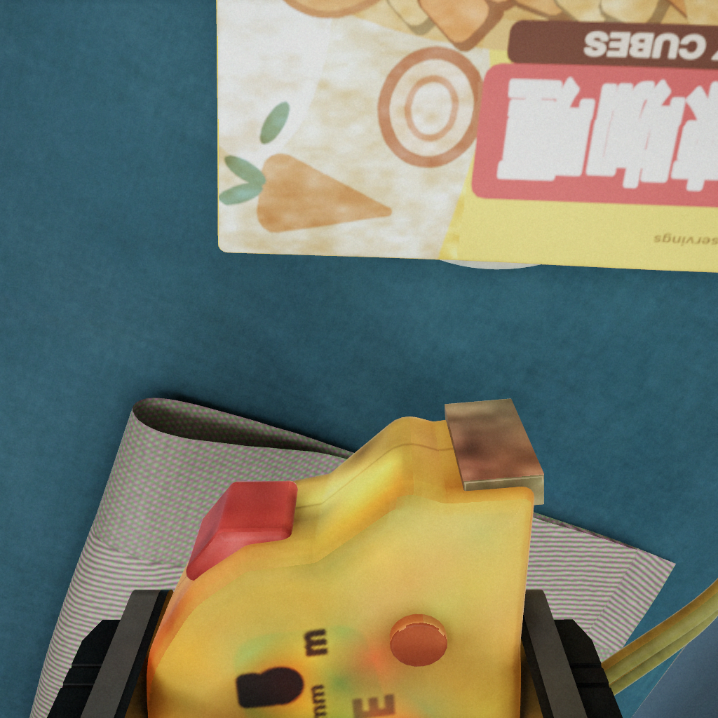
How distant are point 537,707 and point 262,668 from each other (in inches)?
1.72

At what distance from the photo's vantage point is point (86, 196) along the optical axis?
0.25 m

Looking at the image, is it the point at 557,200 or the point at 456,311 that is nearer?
the point at 557,200

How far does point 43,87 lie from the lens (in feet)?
0.76

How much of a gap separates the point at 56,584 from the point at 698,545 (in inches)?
10.46

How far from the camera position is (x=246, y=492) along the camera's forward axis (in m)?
0.13

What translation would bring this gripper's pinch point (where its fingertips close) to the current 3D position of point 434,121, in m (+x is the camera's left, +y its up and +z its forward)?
(-0.020, 0.104, 0.020)

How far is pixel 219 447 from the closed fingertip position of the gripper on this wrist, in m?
0.12

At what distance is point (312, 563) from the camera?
114mm

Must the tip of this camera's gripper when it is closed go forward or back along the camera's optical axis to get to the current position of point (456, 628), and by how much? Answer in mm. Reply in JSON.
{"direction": "back", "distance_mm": 24}

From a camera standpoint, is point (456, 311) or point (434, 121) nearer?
point (434, 121)

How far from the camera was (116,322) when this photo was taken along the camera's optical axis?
26.2 cm

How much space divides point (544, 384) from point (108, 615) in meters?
0.18

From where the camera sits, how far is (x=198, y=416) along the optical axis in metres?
0.27

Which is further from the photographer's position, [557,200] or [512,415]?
[557,200]

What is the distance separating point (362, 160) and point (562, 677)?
111 millimetres

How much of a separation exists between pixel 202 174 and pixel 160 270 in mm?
36

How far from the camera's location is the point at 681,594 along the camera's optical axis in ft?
1.03

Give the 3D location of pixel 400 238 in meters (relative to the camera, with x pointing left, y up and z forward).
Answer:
(-0.010, 0.028, 0.172)

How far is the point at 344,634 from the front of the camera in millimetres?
118

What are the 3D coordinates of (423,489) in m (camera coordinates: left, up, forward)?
(-0.010, -0.020, 0.112)

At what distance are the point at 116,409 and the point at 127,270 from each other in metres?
0.06

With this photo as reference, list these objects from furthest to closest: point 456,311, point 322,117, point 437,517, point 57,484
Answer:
point 57,484 > point 456,311 > point 322,117 > point 437,517

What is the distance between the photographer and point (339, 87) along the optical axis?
0.16 meters

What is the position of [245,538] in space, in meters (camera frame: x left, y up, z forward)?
(0.018, -0.029, 0.119)

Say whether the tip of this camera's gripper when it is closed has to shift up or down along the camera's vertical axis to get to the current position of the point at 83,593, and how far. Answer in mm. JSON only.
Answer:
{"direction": "down", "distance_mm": 36}

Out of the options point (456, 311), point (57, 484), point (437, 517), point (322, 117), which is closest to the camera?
point (437, 517)
